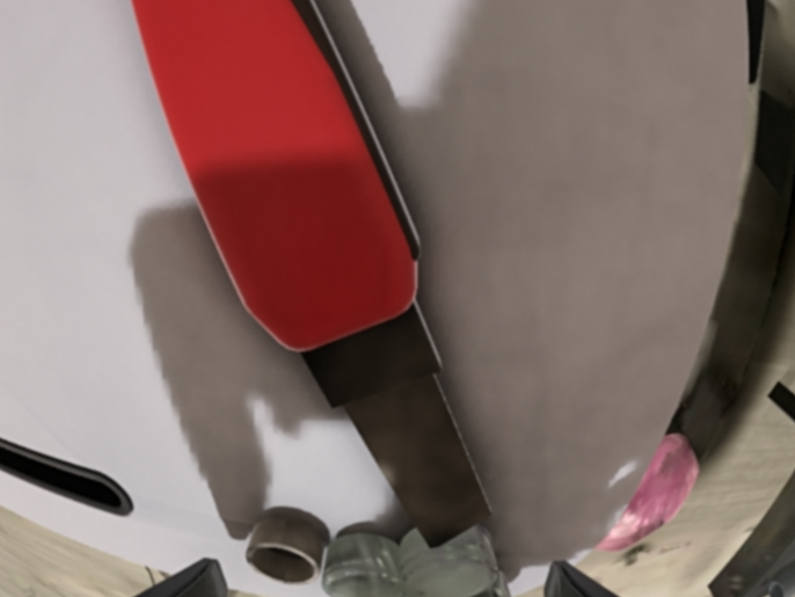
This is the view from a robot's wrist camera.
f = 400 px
Left or right of the gripper: the spot at x=520, y=539?
=> right
How far forward must the end effector still travel before its fingertips draw even with the grey pipe?
=> 3.6 cm
With depth held fixed, what translation aligns the gripper with the grey pipe?
=> right: 29.2 cm; down: 13.5 cm
Operator question: is the spot at x=140, y=428 on the right of the gripper? (yes/no)
=> no
I need the distance from the fingertips to the spot at x=249, y=511.
=> 4.4 cm
What is the depth gap between the gripper fingertips and the spot at x=520, y=539, along the approach direction only?
=> 1.3 cm
Along the line the hand is pointing, how far ahead of the fingertips does the spot at x=140, y=428 lie?
=> 0.6 cm
